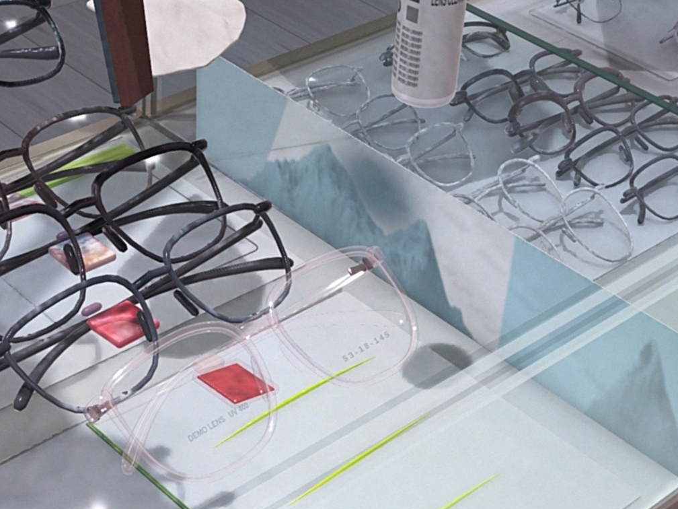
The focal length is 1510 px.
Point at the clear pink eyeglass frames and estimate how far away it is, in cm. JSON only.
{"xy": [219, 375], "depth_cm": 54.1}
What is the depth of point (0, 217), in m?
0.597
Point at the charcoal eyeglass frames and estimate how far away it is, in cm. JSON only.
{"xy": [73, 343], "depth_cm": 55.7}
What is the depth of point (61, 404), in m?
0.548
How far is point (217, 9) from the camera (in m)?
0.803
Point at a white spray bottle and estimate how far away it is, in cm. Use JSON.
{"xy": [426, 56], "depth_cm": 73.3}
